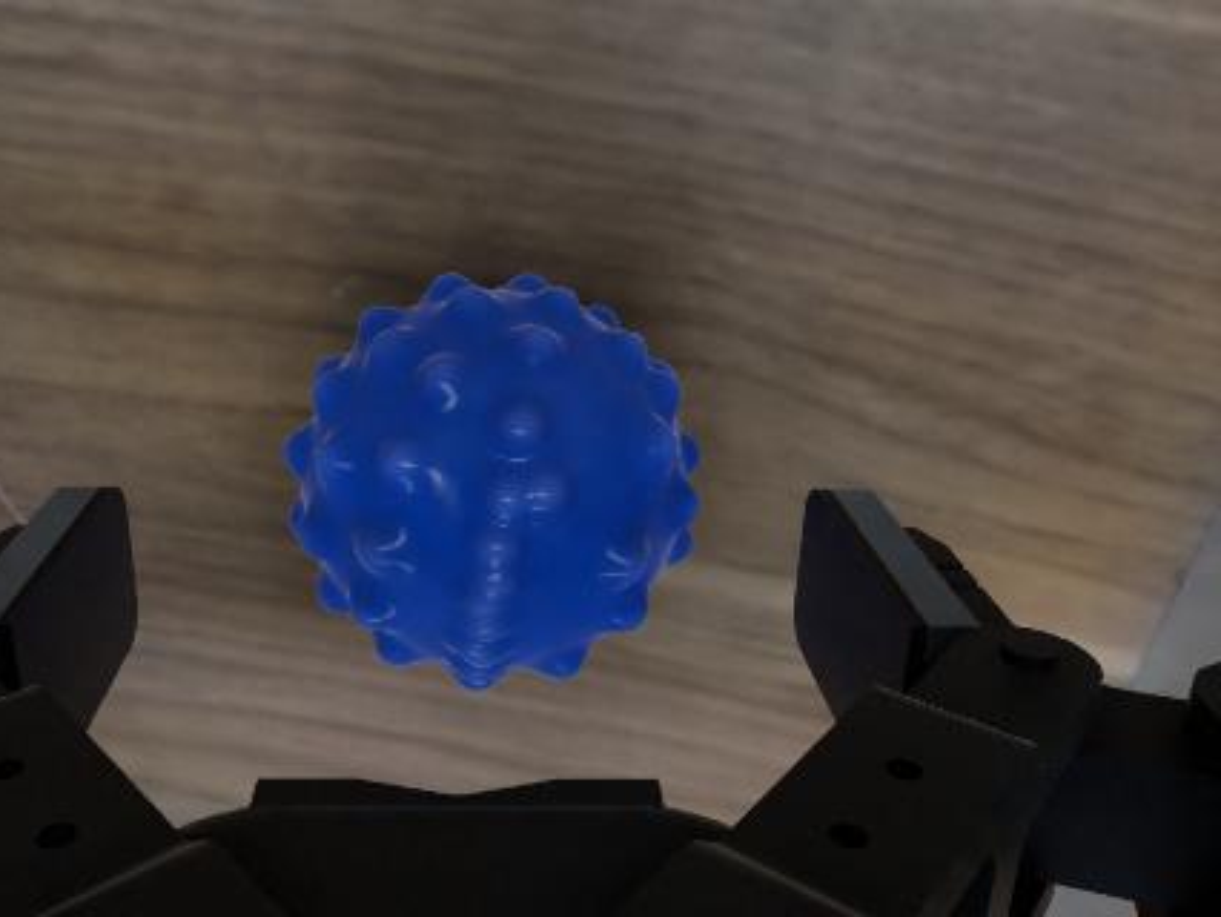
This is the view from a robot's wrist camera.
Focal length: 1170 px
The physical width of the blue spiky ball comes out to 0.055 m.
